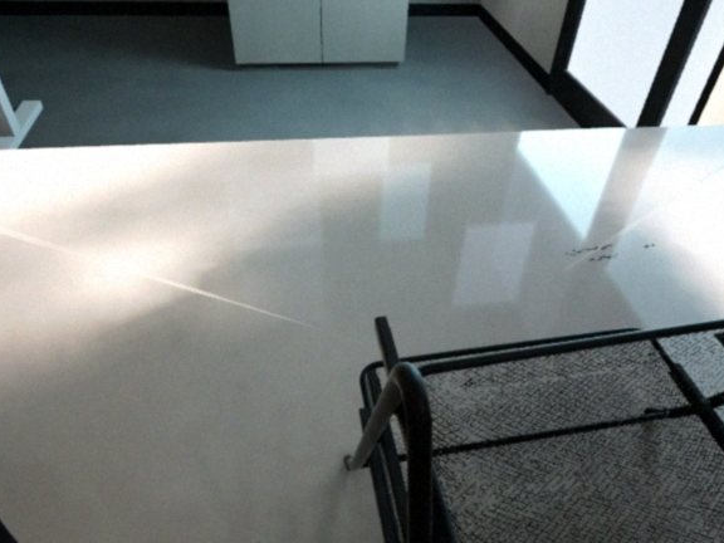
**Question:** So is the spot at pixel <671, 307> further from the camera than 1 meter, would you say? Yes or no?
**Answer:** No

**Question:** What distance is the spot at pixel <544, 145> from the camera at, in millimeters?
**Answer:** Somewhere near 905 millimeters.

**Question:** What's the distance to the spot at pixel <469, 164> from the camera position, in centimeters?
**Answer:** 85.2 centimeters.

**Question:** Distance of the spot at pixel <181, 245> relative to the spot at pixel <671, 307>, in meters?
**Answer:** Somewhere around 0.593 meters.

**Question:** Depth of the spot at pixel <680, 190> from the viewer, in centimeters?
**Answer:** Approximately 81.2 centimeters.

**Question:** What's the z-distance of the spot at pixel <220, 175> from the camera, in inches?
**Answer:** Approximately 31.8 inches.

